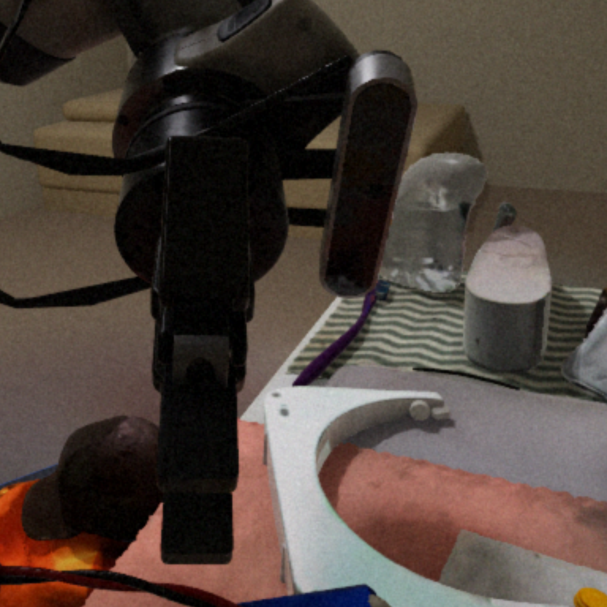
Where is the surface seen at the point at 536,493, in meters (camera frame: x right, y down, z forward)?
(0.137, 0.110, 0.464)

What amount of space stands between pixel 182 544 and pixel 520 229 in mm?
582

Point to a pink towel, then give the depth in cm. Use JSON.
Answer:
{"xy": [373, 487], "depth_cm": 46.5}

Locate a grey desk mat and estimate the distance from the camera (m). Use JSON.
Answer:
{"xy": [569, 437], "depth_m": 0.520}

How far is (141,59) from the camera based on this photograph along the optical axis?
13.25 inches

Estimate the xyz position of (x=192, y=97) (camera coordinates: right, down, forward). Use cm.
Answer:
(-5.2, -9.6, 31.0)

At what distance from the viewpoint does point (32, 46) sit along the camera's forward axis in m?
0.34

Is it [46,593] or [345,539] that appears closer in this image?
[345,539]

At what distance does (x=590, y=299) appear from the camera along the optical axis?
0.72 m

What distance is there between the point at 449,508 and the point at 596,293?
37.2 centimetres

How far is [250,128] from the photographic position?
0.30 metres

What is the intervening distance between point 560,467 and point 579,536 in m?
0.06

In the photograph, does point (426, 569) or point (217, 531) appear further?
point (426, 569)

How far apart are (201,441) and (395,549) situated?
256 millimetres

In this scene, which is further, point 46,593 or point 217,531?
point 46,593

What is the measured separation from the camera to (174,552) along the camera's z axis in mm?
213

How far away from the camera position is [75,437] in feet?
3.36

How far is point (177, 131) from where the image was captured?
286mm

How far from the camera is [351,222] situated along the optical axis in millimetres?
325
